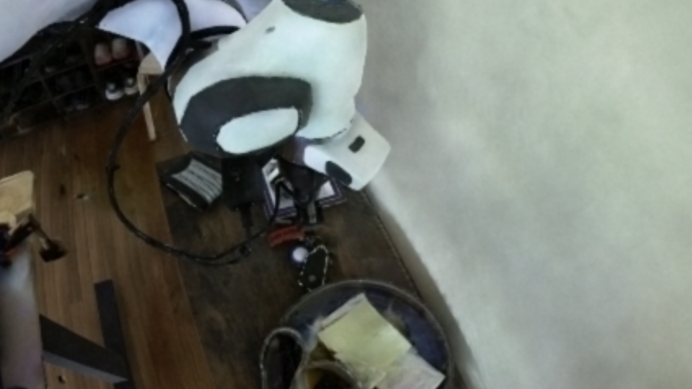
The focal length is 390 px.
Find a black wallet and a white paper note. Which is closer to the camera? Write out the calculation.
Black wallet: at (202, 187), depth ≈ 67.8 cm
White paper note: at (419, 375), depth ≈ 50.4 cm
Compare the depths: 50.4 < 67.8
Answer: white paper note
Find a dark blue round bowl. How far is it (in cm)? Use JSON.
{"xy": [422, 323], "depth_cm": 54.8}
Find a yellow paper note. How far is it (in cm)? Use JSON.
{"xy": [372, 337], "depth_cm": 53.3}
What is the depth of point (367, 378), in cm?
51.3
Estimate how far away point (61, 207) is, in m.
1.529
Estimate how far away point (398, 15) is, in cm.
46.1
